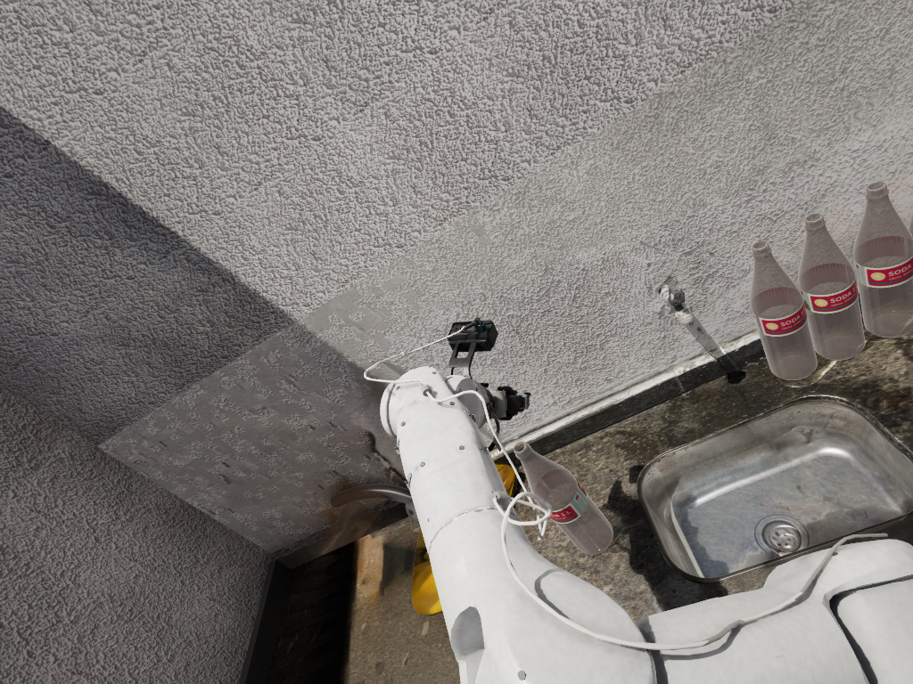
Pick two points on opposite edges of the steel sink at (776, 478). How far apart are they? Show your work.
Physical span ~ 27.5 cm
Opposite edges: (755, 415), (802, 553)
Span in the image = sqrt((802 - 755)**2 + (553 - 415)**2) = 146 px
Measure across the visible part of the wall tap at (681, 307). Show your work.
Physical span ~ 8.9 cm
Opposite edges: (664, 285), (691, 320)
Span in the image = sqrt((691 - 664)**2 + (320 - 285)**2) = 44 px
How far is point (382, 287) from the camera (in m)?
0.934
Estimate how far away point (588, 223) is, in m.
0.880
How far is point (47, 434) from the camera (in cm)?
105.6
